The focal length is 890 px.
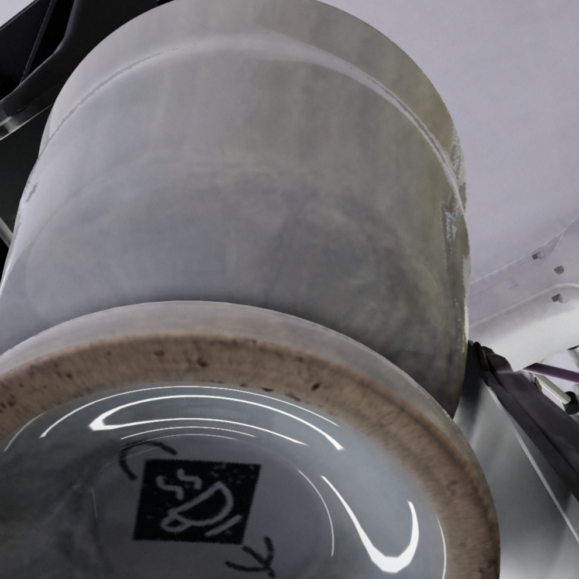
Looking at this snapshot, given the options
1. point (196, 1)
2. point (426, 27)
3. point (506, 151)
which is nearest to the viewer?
point (196, 1)

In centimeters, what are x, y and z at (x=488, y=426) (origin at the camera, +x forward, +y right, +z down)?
(12.6, 2.8, 1.9)

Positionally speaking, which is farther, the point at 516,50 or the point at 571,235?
the point at 516,50

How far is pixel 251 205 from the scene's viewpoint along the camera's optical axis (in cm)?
11.0

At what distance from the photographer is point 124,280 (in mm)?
110

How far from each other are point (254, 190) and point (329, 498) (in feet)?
0.125

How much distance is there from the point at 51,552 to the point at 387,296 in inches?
1.99

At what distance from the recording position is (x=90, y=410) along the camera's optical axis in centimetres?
8.7

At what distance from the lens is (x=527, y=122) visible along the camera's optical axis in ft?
2.792

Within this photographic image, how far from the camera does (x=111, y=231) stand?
0.111 metres

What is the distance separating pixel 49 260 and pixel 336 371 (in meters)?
0.049

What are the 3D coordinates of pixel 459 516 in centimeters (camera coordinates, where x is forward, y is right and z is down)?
(9.1, 1.7, 2.3)

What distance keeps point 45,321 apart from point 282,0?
2.90 inches

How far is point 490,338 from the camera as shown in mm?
535

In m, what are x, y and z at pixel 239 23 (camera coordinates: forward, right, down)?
(0.148, -0.008, -0.044)

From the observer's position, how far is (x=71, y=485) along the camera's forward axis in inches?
3.92

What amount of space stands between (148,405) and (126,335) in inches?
0.41

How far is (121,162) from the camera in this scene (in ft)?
0.381

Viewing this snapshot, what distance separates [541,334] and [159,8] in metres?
0.424

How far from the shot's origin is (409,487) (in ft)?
0.296

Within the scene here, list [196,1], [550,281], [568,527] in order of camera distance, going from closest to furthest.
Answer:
1. [568,527]
2. [196,1]
3. [550,281]

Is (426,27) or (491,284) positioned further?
(426,27)

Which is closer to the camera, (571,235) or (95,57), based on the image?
(95,57)
